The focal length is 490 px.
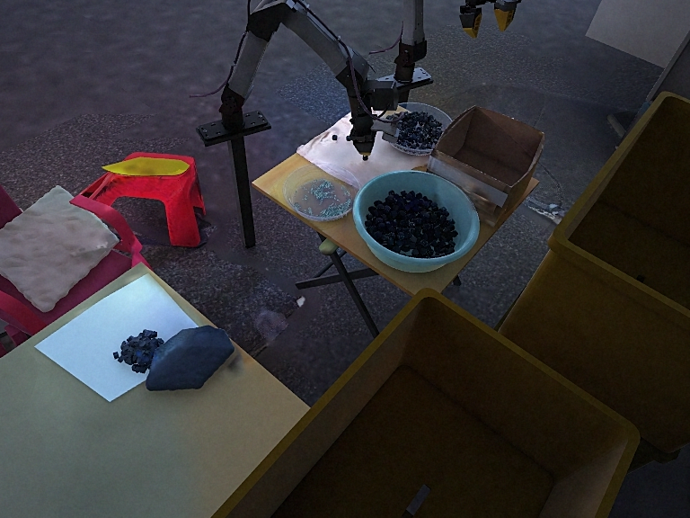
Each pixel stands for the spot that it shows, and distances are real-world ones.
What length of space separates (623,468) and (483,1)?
113.6 cm

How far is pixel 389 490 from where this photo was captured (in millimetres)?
1097

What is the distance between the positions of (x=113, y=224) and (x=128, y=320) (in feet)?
1.147

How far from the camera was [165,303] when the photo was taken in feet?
3.785

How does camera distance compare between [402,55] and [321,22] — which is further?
[402,55]

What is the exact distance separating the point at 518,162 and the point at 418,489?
94.2 centimetres

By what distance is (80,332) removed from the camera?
1.093m

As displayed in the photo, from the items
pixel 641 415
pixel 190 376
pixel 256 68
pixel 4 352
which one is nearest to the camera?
pixel 190 376

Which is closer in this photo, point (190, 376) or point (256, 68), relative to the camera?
point (190, 376)

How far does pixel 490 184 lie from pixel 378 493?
0.781 m

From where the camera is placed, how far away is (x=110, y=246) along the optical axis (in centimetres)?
141.2

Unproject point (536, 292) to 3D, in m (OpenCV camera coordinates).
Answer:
(0.423, 0.074, 1.072)

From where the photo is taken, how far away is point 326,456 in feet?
3.719

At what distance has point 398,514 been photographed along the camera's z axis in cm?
106.8

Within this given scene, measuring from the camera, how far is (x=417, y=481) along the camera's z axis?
1.113 metres

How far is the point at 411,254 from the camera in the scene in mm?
1235

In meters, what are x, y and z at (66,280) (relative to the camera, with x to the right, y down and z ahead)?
(-0.759, 0.057, 1.325)
